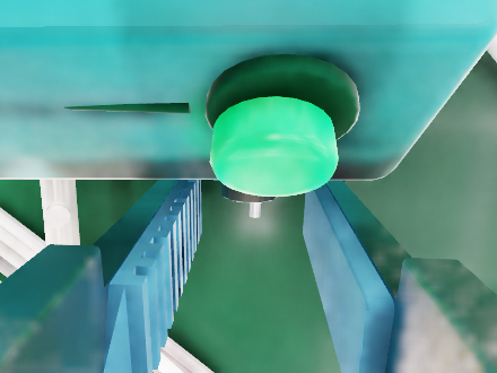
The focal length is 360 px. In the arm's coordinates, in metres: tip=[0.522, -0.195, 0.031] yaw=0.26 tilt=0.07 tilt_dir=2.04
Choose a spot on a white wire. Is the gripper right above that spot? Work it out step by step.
White wire: at (17, 259)
Where the gripper would land: (252, 185)
Gap right in the picture ≈ -0.071 m
Gap up in the picture ≈ -0.025 m
Picture right, in the arm's axes = (cos(yaw), sin(yaw)) = (cos(0.26), sin(0.26)) = (0.966, 0.257)
Picture up, in the arm's axes = (-sin(yaw), cos(yaw)) = (-0.257, 0.966)
Move = gap right * picture right + gap up * picture up = -0.071 * (0.966, 0.257) + (-0.025) * (-0.257, 0.966) = (-0.062, -0.042) m
New position = tip + move = (0.522, -0.195) + (-0.062, -0.042) = (0.460, -0.237) m
Distance to move = sqrt((-0.062)^2 + (-0.042)^2) = 0.075 m
Lined up (within 0.02 m)? 0.075 >= 0.02, so no
